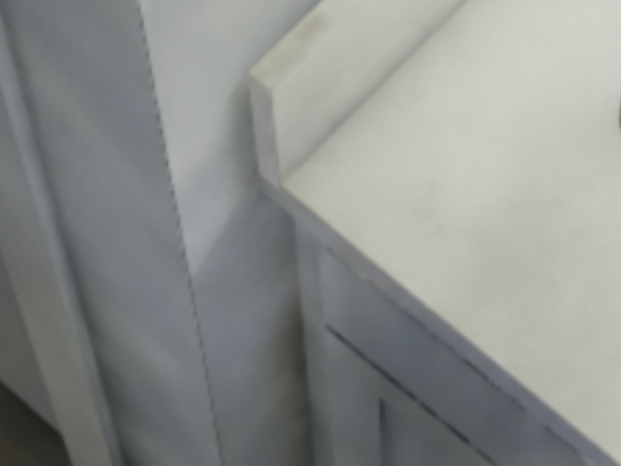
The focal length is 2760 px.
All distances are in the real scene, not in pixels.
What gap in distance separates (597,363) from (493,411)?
0.492ft

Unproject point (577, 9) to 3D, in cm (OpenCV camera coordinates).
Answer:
(19.9, -16.7, 205.3)

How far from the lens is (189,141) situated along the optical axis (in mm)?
1869

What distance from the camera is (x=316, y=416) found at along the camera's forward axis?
2.519 m

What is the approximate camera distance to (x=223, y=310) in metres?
2.148

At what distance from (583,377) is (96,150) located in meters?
0.380

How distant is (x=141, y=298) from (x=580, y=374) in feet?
1.365

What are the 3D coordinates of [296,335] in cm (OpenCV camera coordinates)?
(-1.2, 8.7, 233.8)

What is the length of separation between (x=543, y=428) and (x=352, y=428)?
402 mm

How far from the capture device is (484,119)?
2.018 meters

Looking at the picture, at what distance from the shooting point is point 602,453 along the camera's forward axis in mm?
1913

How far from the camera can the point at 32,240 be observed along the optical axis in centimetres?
225.4

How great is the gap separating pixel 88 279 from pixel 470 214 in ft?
1.371

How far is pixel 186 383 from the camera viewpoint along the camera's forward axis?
2.288 metres

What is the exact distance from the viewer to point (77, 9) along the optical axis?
5.779 ft

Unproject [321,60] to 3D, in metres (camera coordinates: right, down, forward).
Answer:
(0.008, -0.119, 1.902)

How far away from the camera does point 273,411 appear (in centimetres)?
242.9

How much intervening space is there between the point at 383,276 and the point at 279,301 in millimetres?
276
